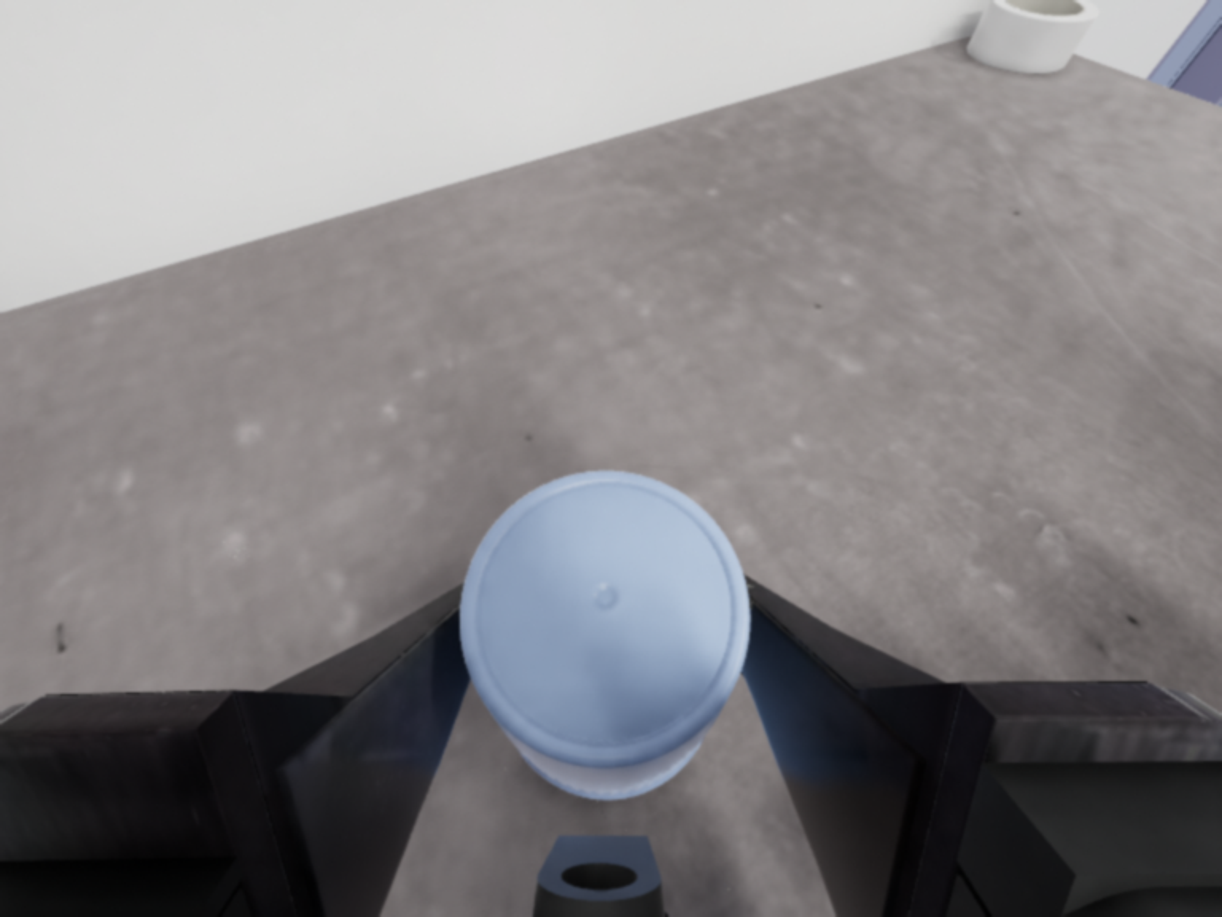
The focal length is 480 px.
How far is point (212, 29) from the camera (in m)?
0.294
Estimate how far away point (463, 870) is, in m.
0.176
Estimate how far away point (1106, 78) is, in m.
0.544
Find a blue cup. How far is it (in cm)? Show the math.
Location: (589, 567)
Edge pixels: (522, 755), (683, 493)
Span in the image = sqrt((683 - 522)^2 + (755 - 493)^2) = 308 px
Actual span: about 5.7 cm
Distance from the camera = focal length * actual span / span in the image = 480 * 5.7 / 308 = 8.9 cm
